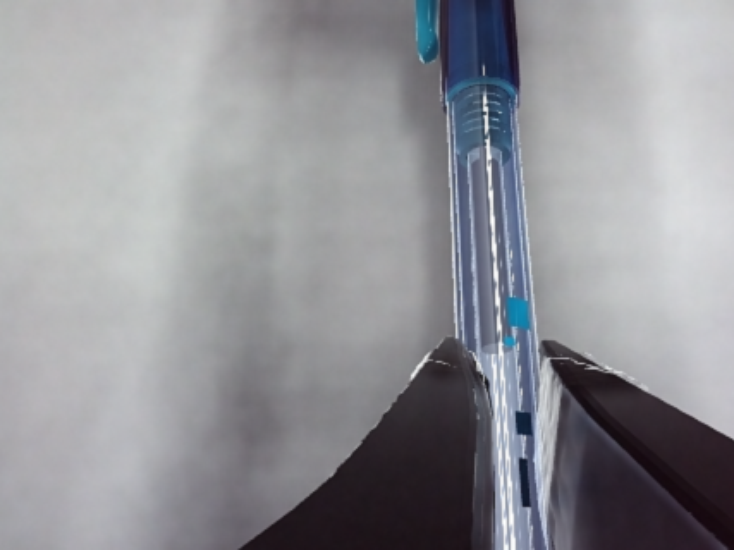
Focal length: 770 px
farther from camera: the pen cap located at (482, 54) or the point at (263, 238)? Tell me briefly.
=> The point at (263, 238) lies farther out.
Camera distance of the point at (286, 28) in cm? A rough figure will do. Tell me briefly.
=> Close to 17 centimeters.
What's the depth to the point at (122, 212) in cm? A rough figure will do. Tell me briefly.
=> It's about 15 centimeters away.
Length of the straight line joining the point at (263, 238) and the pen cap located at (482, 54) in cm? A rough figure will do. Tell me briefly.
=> 5 centimeters
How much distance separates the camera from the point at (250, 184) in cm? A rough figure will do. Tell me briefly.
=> 15 centimeters or so.
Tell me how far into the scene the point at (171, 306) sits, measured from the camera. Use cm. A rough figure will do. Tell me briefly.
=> 14 centimeters from the camera.
